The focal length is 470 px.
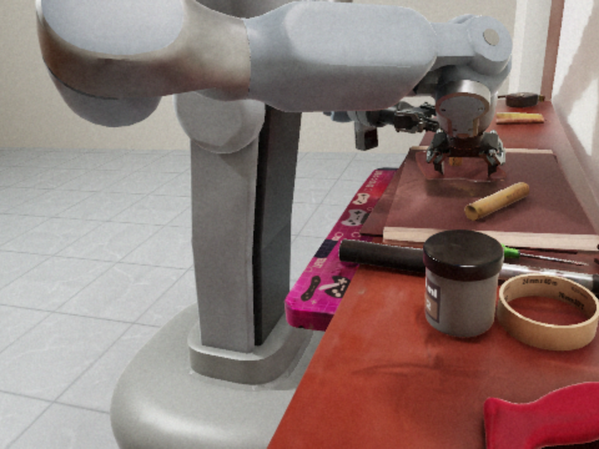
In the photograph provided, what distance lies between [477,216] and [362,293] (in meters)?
0.214

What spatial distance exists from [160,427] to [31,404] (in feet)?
2.218

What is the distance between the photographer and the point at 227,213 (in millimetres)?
828

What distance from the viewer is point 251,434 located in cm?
89.0

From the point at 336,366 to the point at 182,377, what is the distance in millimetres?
704

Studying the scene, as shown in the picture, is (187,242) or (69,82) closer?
(69,82)

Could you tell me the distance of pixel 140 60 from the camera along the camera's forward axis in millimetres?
351

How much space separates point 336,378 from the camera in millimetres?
409

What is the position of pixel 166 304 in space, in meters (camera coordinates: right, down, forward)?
(-0.484, 0.295, 1.778)

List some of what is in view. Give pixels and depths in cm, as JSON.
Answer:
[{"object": "red handled hacksaw", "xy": [504, 419], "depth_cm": 32.4}, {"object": "jar", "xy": [451, 309], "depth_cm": 42.3}, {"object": "curled yellow sandpaper", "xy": [516, 120], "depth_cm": 104.5}, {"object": "beige masking tape roll", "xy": [559, 339], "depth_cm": 40.0}]

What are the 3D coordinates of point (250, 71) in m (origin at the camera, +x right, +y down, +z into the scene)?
(-0.042, -0.132, 0.415)

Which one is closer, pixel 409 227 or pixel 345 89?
pixel 345 89

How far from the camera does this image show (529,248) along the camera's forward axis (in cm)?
56.1

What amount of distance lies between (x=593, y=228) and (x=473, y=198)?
0.552ft

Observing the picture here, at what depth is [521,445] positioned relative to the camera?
309mm

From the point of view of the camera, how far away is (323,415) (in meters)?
0.374

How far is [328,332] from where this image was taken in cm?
46.5

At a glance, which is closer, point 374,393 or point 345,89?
point 374,393
